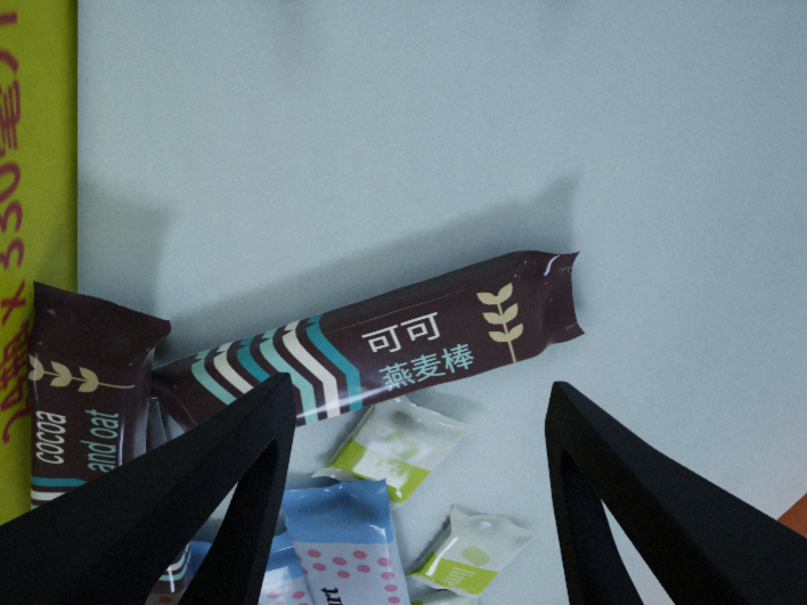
Ignoring sideways offset, the dark brown candy bar @ (325, 364) is ahead of the fingertips along the gripper's pointing direction by 39 mm.
Horizontally, the dark brown candy bar @ (325, 364) is offset from the gripper to the left.
Aligning the TCP with the little green sweet @ (459, 554) requires a shift to the right.
The range from the camera to the little green sweet @ (459, 554) is 237 mm.
Compared with the fingertips, pixel (428, 603) sits off to the side by 5 mm to the right.
